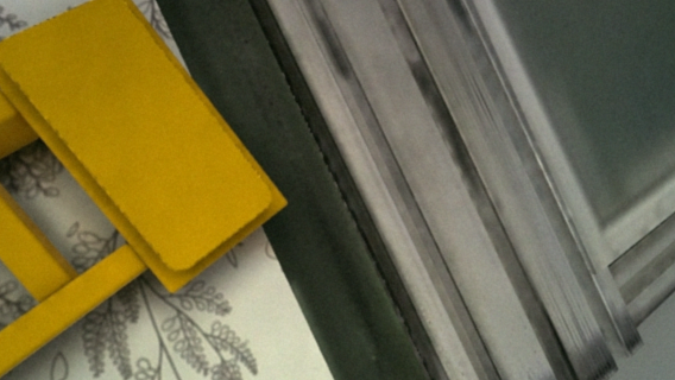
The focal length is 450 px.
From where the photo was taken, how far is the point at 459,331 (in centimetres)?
16.7

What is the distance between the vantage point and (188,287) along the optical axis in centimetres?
12.2

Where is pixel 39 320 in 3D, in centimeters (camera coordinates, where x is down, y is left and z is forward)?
(2.6, 5.9, 9.3)

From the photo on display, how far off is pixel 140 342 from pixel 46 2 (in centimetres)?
9.1

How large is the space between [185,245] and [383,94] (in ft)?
0.297

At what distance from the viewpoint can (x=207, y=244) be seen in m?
0.102

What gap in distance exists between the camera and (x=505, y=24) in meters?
0.184

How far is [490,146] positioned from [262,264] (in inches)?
3.92

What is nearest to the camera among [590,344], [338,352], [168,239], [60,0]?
[168,239]

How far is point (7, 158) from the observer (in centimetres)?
11.3

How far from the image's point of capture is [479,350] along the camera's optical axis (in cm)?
16.8

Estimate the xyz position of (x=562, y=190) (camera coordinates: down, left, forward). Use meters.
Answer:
(0.000, -0.091, 0.181)

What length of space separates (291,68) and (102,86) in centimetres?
6.9

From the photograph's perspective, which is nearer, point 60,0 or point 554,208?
point 60,0

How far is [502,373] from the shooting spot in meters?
0.161

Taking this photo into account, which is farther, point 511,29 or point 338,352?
point 511,29

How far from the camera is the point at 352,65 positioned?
0.520ft

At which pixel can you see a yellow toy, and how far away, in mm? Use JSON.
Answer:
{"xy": [114, 58], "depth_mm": 101}
